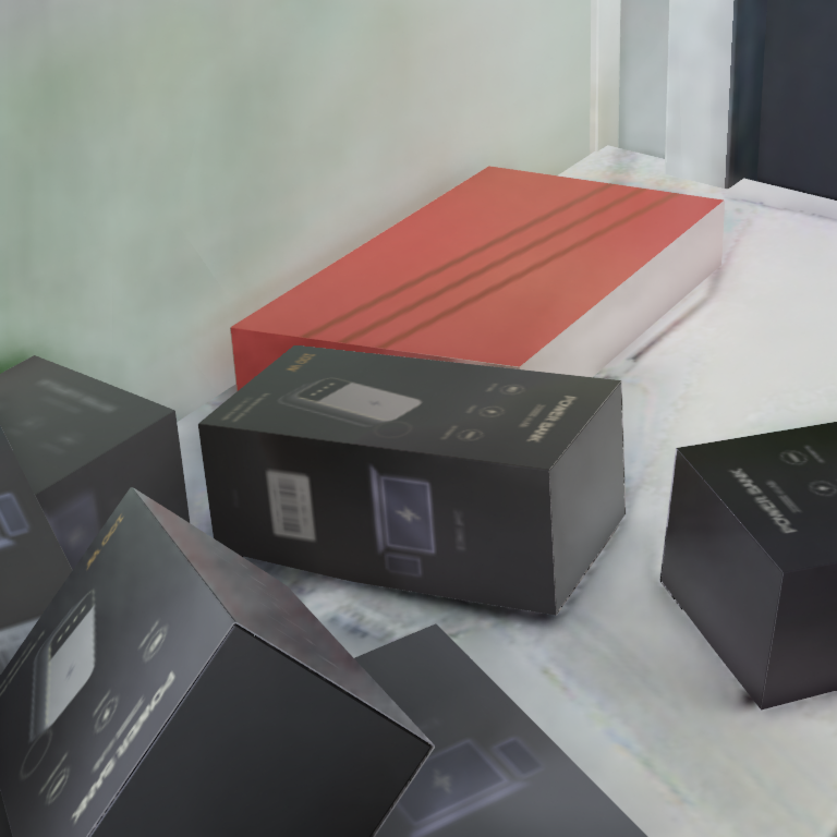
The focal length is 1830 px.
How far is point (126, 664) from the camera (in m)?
0.569
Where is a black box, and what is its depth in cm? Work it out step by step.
Location: (306, 475)
Endpoints: (202, 455), (625, 501)
Size in the image = √((625 − 202)² + (501 − 455)²) = 425 px
True size ≈ 20.6 cm
Distance = focal length × true size / size in the image = 1830 × 20.6 / 425 = 88.7 cm
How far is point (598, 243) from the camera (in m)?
1.078
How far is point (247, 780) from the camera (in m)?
0.526
